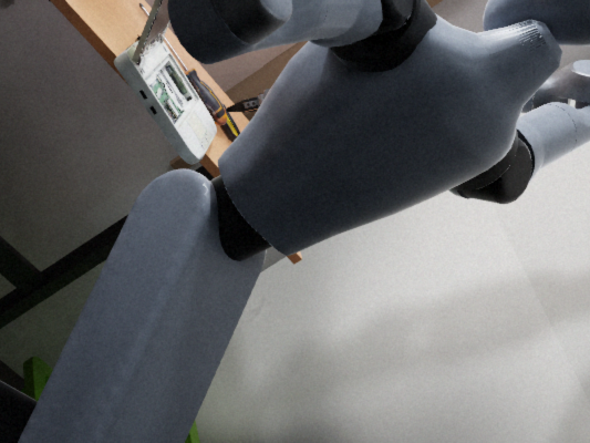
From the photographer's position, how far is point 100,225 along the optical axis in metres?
2.870

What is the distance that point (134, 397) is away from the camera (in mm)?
1810

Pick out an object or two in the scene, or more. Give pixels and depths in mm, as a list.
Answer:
- white laptop [190, 134]: 2150 mm

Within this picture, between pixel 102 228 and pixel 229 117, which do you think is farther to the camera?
pixel 102 228

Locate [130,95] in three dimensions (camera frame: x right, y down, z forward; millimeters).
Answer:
(-322, -246, 2692)

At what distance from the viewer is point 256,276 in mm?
1978

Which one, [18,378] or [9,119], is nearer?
[9,119]

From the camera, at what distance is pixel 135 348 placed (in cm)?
181.3

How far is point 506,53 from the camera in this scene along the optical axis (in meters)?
1.786

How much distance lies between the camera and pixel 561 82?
88.96 inches

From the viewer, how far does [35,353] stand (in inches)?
120.12

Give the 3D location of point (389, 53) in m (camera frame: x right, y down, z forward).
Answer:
(0.119, -0.211, 1.732)

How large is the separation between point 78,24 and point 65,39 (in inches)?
20.79

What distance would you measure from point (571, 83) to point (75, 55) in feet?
3.114

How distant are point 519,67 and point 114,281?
2.033ft

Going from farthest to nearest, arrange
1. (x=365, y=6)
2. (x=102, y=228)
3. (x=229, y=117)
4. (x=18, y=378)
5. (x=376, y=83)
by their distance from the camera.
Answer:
(x=18, y=378) → (x=102, y=228) → (x=229, y=117) → (x=376, y=83) → (x=365, y=6)

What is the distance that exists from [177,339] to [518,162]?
0.562m

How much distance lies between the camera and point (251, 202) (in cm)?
185.6
